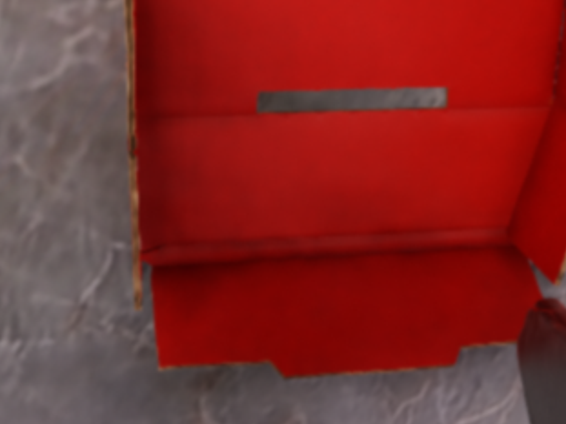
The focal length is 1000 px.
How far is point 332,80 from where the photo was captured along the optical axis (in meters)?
0.173

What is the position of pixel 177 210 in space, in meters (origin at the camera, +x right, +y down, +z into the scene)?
(-0.019, 0.000, 0.177)

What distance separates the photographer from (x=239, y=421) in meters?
0.200

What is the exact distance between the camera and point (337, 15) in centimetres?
16.8

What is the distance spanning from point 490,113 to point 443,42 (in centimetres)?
1.7

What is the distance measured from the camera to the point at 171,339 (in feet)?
0.566

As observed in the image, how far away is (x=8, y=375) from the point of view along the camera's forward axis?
0.187 meters

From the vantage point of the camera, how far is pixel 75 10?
16.2cm

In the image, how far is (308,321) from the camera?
178 mm

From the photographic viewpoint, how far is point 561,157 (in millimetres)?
177

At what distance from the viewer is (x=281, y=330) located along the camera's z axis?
0.578 ft

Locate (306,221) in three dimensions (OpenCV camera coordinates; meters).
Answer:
(0.004, 0.001, 0.183)

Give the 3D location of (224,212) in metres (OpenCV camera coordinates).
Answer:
(-0.010, 0.000, 0.179)
